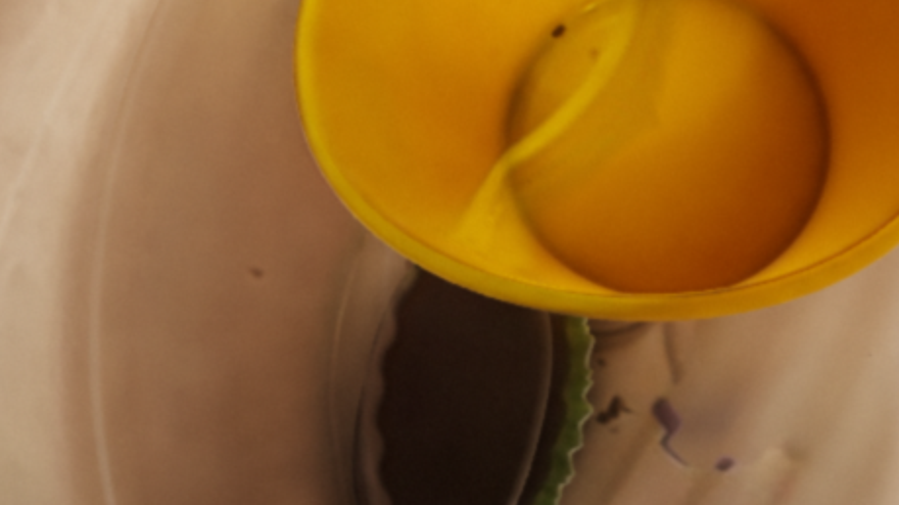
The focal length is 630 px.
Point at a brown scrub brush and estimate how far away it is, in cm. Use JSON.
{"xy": [510, 410], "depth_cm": 18.7}
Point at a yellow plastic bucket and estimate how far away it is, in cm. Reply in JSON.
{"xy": [619, 130], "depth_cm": 22.1}
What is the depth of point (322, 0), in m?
0.157
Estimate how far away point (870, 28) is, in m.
0.135
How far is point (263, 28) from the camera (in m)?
0.163
